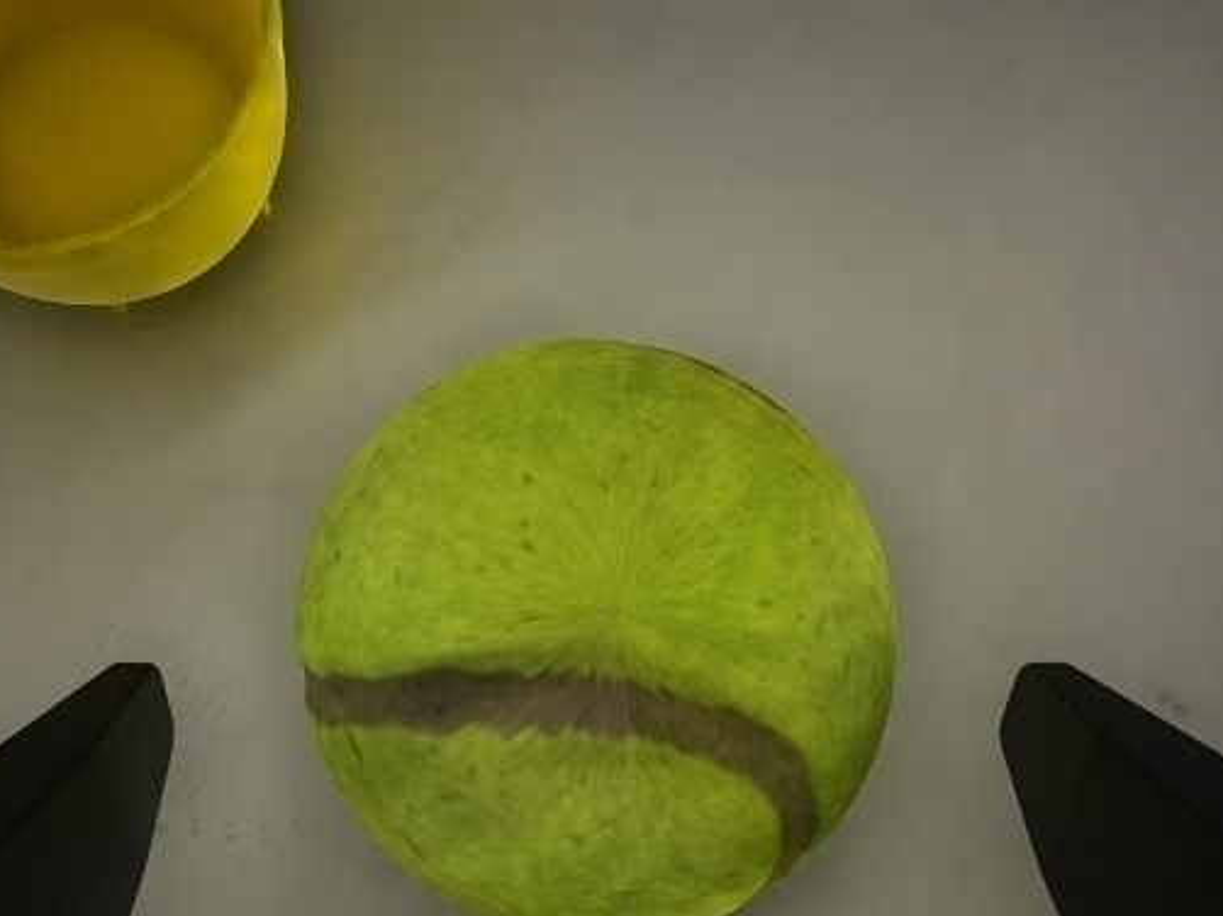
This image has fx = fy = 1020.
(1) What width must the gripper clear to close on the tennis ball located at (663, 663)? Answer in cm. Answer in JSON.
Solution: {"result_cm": 5.6}
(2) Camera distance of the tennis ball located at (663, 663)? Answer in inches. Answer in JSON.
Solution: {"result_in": 3.2}
